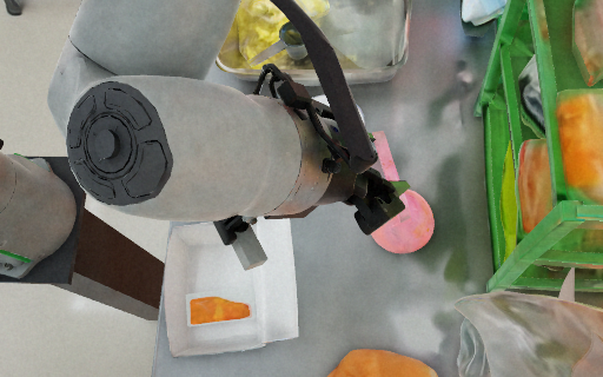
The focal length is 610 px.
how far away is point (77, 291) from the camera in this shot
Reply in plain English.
Point (77, 291) sits about 125.1 centimetres away.
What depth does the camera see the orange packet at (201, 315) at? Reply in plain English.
Its depth is about 84.9 centimetres.
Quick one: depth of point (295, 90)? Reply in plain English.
That's 42.8 centimetres.
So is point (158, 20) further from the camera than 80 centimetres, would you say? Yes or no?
No.
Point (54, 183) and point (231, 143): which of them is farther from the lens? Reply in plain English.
The more distant is point (54, 183).
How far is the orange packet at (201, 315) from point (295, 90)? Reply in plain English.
Best guess: 50.7 centimetres.
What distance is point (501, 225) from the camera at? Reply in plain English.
The camera is 85.3 centimetres from point (501, 225).
